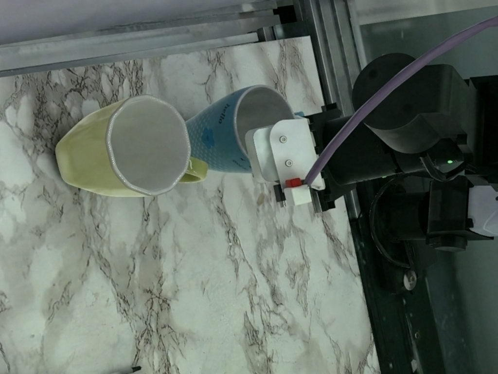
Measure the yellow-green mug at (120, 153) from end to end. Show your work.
True span ≈ 12.4 cm
Edge pixels: (60, 174), (187, 131)
Apparent span = √((187 - 60)² + (174 - 131)²) = 134 px
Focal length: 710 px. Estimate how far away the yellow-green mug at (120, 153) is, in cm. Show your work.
Distance from the camera = focal length × true span / apparent span = 710 × 12.4 / 134 = 65.7 cm
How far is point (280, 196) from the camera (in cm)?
53.4
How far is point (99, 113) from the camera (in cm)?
60.5
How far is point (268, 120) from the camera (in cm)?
72.3
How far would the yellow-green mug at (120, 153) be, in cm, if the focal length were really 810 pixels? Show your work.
Distance from the camera = focal length × true span / apparent span = 810 × 12.4 / 134 = 75.0 cm
